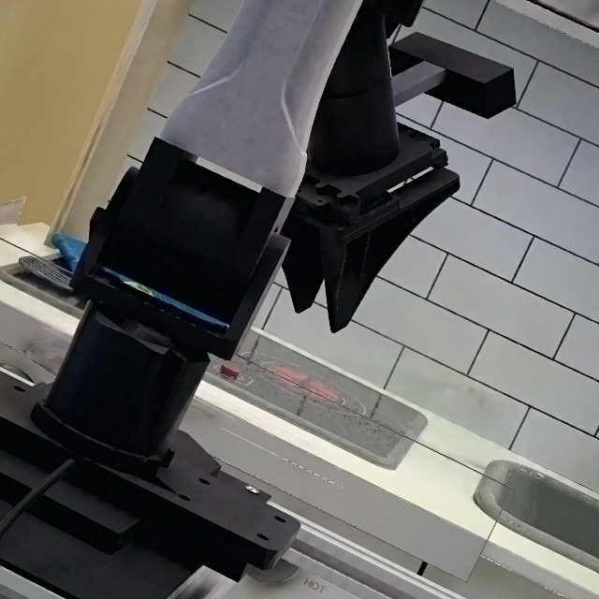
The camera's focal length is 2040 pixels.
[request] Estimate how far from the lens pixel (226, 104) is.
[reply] about 0.923 metres
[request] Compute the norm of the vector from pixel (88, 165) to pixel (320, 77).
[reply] about 0.522 metres
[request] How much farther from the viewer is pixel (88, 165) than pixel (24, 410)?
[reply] about 0.476 metres
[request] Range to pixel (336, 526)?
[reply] about 1.209 metres
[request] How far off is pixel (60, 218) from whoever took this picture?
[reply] about 1.430 metres
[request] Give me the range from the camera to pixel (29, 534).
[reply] about 0.866 metres
